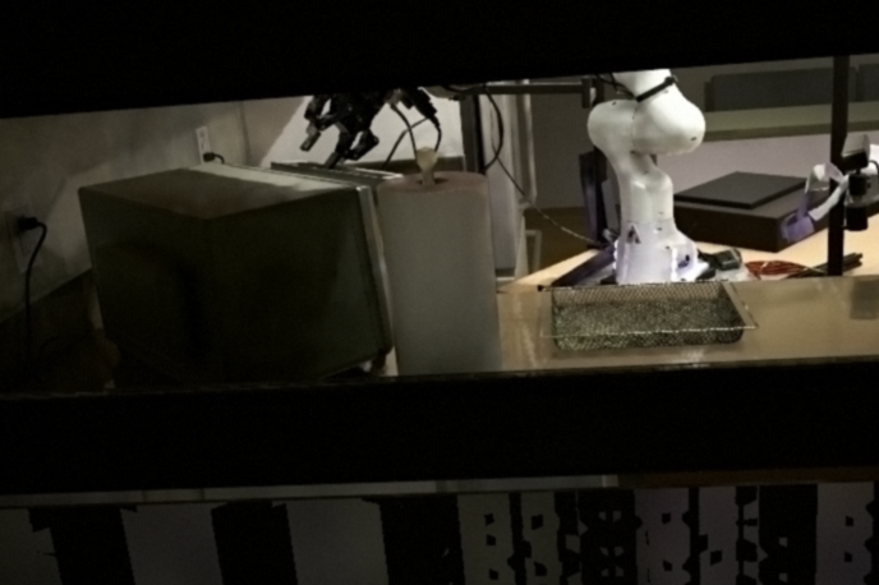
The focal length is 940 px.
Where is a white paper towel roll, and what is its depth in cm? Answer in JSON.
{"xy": [458, 254], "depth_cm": 110.0}
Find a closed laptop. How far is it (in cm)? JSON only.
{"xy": [763, 192], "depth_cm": 247.6}
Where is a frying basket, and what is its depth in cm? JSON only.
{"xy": [555, 325], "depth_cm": 146.9}
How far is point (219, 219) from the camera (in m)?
1.155
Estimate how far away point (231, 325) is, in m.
1.186
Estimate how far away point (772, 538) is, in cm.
107.9
